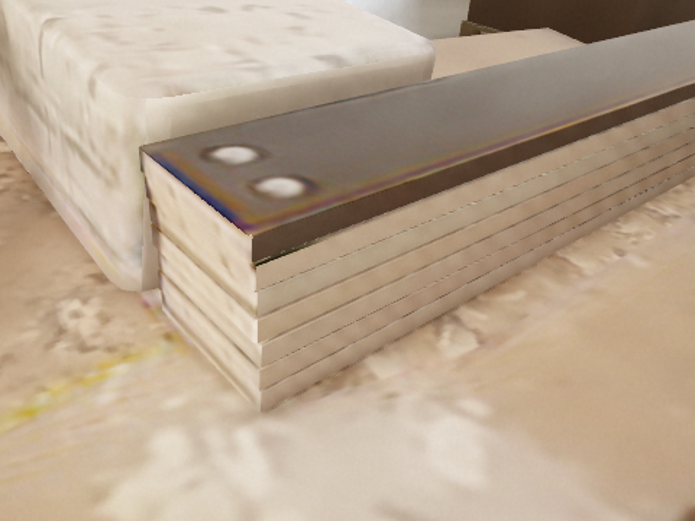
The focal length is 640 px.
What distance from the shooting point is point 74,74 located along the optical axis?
0.30m

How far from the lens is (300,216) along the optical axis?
0.734 ft

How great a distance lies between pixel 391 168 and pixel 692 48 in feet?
1.14

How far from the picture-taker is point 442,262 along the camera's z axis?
0.30m

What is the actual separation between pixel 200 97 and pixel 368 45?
112 mm

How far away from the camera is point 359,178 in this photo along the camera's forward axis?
0.25m

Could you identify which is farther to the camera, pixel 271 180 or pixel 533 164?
pixel 533 164

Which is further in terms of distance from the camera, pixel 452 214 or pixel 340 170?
pixel 452 214

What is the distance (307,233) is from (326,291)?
30 millimetres

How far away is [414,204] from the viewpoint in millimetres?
263

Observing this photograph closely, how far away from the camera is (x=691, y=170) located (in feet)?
1.56

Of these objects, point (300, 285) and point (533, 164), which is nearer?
point (300, 285)

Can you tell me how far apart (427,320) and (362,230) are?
0.08 metres

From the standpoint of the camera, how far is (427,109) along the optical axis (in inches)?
12.68

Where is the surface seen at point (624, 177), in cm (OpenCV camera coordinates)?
(17.1, -5.1, 39.5)

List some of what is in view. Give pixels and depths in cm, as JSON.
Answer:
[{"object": "light brown strip", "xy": [407, 281], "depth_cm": 28.3}]

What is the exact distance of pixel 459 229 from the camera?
0.30 meters

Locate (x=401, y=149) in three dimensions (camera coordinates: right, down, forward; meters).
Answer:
(0.024, -0.048, 0.278)
